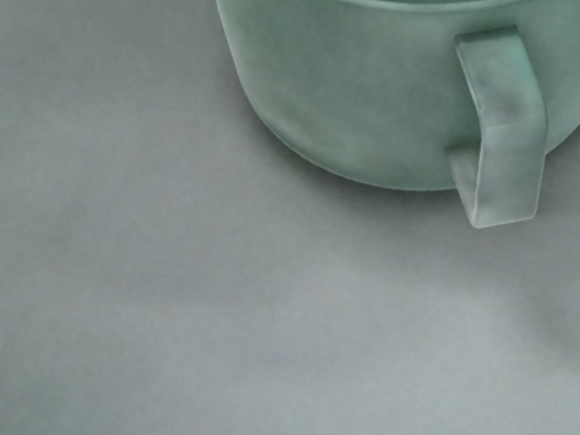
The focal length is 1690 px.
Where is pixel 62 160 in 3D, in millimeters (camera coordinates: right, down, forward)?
(-67, -17, 497)

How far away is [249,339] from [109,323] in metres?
0.039

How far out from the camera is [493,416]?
0.440 m

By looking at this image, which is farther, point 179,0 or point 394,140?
point 179,0

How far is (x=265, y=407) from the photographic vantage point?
1.460ft

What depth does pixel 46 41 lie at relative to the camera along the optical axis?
1.723 feet

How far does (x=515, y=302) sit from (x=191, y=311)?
0.088m

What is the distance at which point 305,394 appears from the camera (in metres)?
0.447

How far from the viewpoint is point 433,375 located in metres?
0.448

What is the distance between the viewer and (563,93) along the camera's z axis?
17.85 inches

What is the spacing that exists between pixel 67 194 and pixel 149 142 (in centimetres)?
3.0

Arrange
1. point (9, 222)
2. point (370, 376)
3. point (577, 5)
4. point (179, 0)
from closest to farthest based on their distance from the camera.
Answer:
point (577, 5), point (370, 376), point (9, 222), point (179, 0)

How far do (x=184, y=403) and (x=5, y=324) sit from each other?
5.6 centimetres

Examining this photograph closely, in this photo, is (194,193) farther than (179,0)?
No

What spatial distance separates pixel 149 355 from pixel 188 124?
3.17 inches

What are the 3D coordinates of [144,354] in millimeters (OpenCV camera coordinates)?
(-39, 37, 456)

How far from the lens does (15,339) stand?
0.461 meters

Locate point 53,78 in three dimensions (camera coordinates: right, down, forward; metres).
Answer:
(-0.072, -0.042, 0.516)

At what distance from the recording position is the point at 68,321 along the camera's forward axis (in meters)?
0.464

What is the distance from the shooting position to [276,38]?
0.439 meters

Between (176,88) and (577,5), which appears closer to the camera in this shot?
(577,5)

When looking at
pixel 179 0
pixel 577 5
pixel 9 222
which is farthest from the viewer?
pixel 179 0

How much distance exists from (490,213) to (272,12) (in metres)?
0.075
